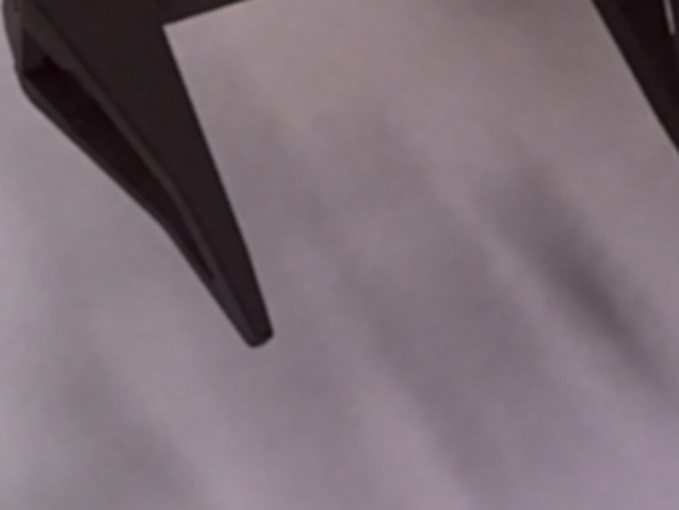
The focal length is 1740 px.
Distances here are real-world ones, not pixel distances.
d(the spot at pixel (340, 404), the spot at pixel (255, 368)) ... 31 mm
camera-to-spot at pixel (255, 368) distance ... 451 mm
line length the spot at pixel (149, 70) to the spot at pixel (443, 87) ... 224 mm
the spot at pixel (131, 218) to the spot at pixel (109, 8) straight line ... 213 mm
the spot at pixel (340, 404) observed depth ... 431 mm
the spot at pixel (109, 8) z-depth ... 311 mm
